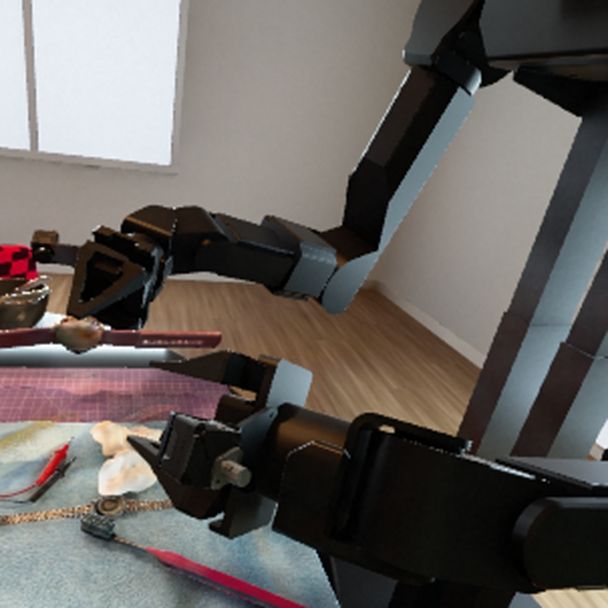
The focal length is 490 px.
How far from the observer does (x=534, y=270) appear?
27.06 inches

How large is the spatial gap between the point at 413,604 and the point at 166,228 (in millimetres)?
782

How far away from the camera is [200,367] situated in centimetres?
28.3

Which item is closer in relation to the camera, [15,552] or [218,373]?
[218,373]

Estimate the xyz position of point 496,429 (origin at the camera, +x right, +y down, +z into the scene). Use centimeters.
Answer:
(27.4, 18.9, 74.8)

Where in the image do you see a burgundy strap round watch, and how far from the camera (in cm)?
(69, 339), 40.7 cm

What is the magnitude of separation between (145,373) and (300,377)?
0.373m

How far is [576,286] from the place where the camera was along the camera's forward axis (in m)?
0.695

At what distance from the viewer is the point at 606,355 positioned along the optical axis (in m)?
0.617

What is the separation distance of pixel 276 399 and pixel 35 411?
0.358m

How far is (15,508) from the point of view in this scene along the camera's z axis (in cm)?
36.1

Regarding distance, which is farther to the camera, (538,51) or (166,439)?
(538,51)

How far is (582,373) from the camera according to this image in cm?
61.8

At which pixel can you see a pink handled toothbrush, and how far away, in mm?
(95, 530), 346 mm

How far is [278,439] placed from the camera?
0.846 feet

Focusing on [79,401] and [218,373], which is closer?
[218,373]

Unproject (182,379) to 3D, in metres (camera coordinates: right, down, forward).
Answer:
(-0.162, 0.101, 0.615)

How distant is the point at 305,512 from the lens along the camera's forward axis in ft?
0.795

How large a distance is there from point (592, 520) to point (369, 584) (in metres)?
0.871
